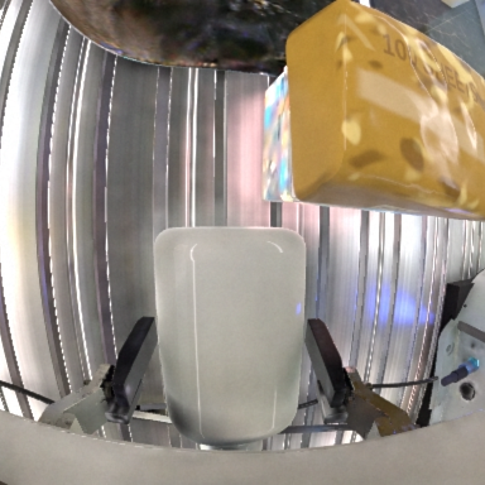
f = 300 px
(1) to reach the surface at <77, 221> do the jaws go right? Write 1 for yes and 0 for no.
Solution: 0
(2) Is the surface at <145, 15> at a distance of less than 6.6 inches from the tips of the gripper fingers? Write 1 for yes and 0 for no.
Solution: 0
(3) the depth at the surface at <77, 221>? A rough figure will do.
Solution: Around 7 inches
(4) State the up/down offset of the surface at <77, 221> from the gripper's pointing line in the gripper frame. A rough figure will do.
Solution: Up 2 inches
